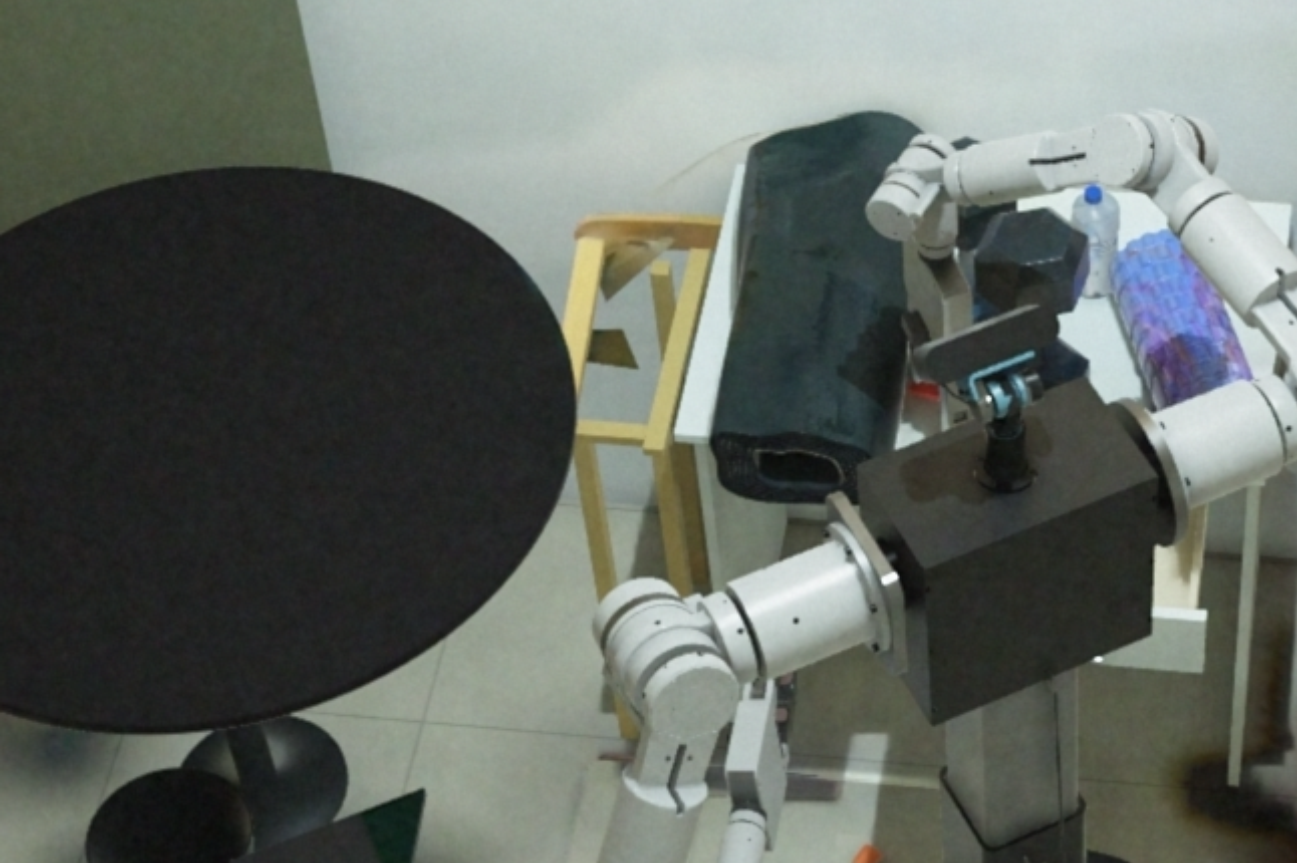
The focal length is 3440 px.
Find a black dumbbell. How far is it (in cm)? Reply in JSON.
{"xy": [1053, 261], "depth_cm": 429.3}
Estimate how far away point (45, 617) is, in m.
4.354
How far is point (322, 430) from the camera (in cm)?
454.7
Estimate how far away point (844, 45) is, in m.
4.676
